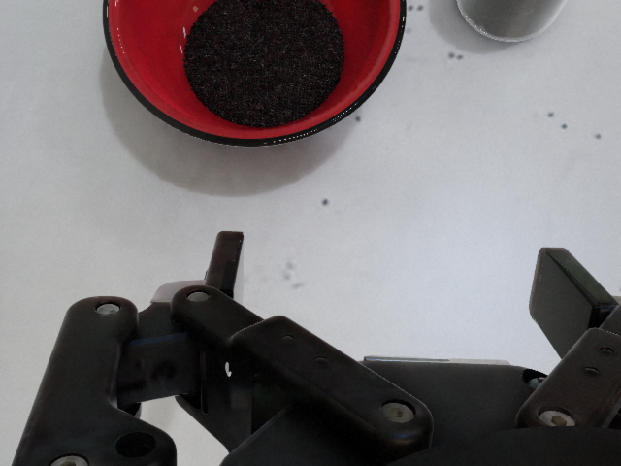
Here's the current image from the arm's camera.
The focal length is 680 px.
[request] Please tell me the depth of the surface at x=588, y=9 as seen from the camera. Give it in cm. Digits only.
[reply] 41.7
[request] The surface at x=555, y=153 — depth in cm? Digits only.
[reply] 39.5
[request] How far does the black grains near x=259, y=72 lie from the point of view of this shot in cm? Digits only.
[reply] 39.4
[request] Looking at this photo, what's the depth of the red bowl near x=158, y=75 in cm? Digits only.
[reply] 37.9
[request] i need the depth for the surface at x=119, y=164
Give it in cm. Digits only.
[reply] 39.4
